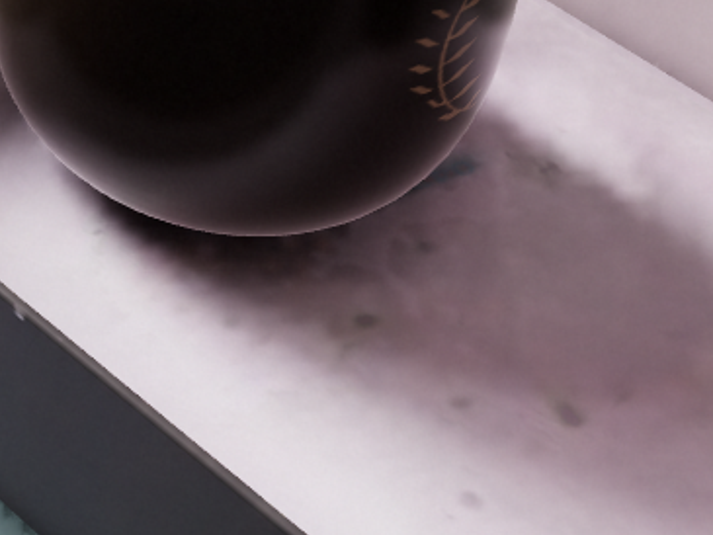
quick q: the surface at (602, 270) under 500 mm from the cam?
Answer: yes
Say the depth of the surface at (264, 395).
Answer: 292 mm
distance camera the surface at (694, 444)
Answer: 304 mm
